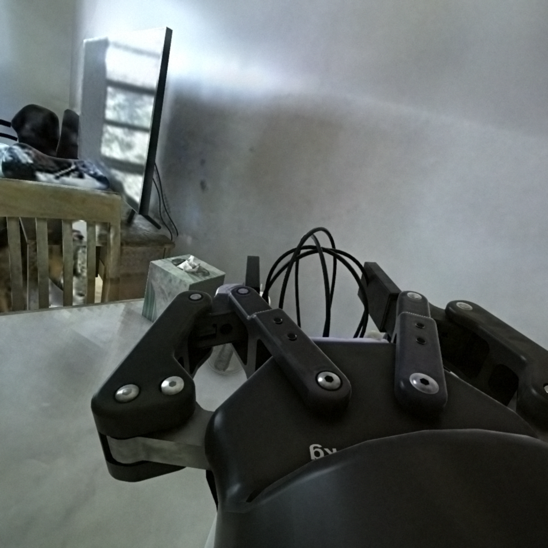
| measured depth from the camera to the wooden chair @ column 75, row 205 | 90 centimeters |
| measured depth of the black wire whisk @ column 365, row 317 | 14 centimeters |
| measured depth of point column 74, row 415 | 40 centimeters |
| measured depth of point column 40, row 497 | 31 centimeters |
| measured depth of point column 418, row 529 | 3 centimeters |
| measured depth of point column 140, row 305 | 68 centimeters |
